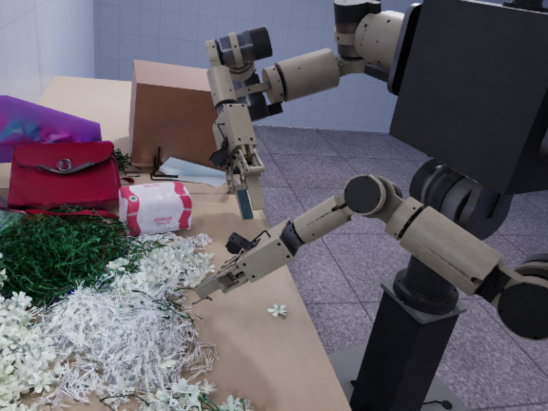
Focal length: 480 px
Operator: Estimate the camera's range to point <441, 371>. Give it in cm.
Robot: 187.9 cm
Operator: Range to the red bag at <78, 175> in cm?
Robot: 103.8 cm
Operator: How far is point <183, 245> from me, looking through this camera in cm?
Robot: 98.2 cm
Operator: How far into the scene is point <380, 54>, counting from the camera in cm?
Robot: 103.9 cm
